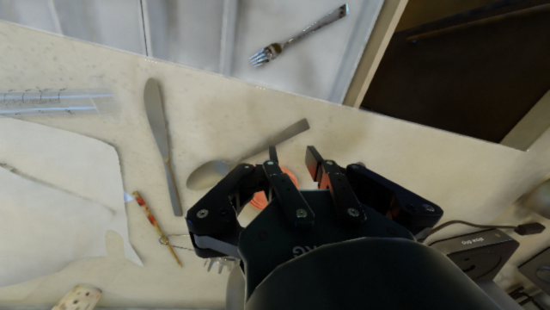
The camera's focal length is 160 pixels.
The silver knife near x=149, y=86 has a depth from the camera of 0.187 meters.
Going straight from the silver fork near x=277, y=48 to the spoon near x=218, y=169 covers 0.256 meters.
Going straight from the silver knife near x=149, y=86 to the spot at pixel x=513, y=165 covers 0.600 meters.
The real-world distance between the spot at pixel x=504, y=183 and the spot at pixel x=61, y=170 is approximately 0.765 meters.
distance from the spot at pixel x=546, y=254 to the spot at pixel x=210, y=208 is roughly 0.871 meters
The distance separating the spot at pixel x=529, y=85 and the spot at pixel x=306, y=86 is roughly 0.414 meters.
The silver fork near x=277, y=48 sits 0.311 meters from the camera.
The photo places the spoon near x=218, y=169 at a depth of 0.250 meters.
